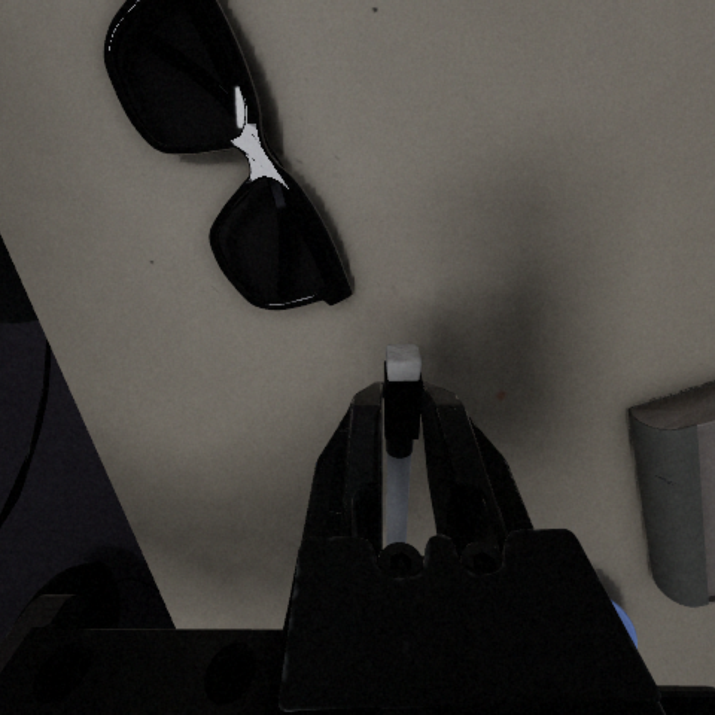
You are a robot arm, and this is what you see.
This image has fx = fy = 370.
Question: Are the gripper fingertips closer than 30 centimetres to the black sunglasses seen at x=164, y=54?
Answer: yes

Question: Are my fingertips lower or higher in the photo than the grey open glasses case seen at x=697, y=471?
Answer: higher

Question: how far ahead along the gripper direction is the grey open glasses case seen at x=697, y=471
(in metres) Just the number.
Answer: 0.043

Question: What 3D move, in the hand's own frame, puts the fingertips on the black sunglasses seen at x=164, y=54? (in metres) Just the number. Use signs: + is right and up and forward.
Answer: [-0.091, +0.100, +0.081]

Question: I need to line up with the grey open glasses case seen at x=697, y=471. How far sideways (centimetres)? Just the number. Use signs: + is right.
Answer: +16.8

